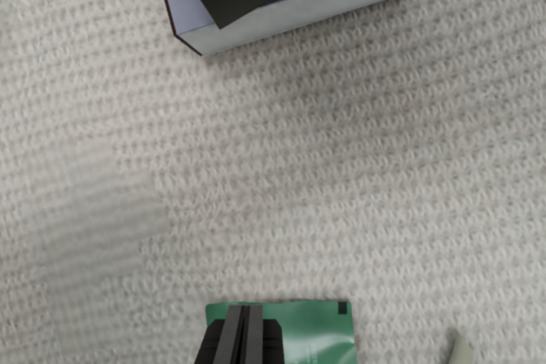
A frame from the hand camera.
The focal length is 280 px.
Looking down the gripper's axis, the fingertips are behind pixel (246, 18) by 4 cm.
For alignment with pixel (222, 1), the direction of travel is left.
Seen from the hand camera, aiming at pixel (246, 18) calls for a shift up.
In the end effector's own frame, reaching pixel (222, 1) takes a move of 1 cm left, 14 cm up and 1 cm forward.
